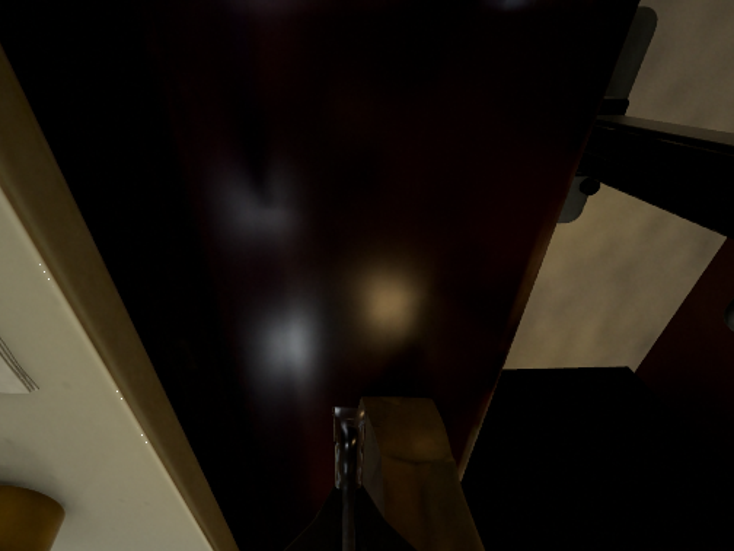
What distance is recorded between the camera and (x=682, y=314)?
1492mm

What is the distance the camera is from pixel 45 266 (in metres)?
0.12

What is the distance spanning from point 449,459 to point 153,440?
14.32 inches

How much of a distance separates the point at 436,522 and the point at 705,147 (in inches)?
24.82

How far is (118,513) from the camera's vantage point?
0.21 metres

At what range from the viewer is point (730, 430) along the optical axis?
1.26 m

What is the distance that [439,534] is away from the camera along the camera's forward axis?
34.5 cm

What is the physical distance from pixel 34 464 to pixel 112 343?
0.377 feet

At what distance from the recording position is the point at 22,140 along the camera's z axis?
0.402ft

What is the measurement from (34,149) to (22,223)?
1.18 inches

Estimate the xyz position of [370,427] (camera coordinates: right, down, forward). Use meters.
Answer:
(0.000, 0.220, 0.446)

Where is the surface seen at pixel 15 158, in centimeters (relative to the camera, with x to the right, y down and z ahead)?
(-12.5, -3.8, 11.8)

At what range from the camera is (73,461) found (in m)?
0.18

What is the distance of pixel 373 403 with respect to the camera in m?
0.48

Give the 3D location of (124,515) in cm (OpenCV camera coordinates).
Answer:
(-17.9, 17.9, 21.1)

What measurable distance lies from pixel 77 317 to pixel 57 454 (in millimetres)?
114

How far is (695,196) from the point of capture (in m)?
0.56

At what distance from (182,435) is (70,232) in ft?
0.50
